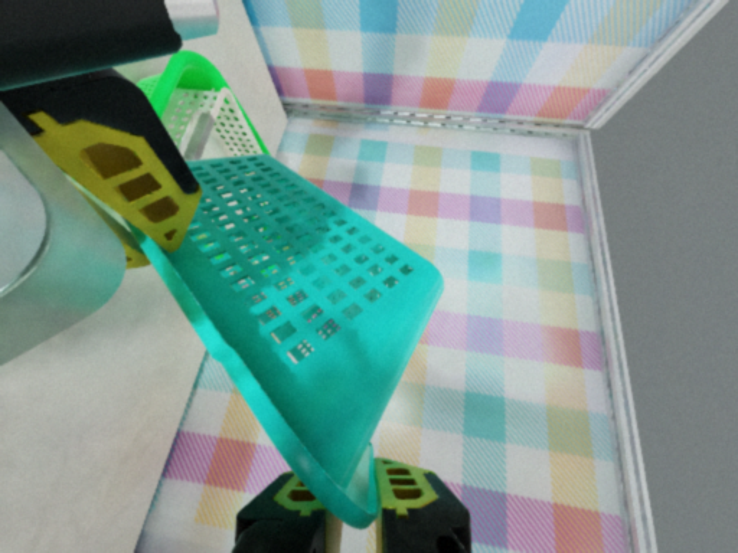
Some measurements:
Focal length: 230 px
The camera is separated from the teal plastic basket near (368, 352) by 9.0 centimeters.
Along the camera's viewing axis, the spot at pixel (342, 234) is 13.7 centimeters out.
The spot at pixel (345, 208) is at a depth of 15.6 centimeters.
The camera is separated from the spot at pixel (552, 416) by 49.4 centimeters.
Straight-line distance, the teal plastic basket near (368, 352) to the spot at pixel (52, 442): 48.9 centimeters.
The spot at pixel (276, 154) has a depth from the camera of 73.2 centimeters.
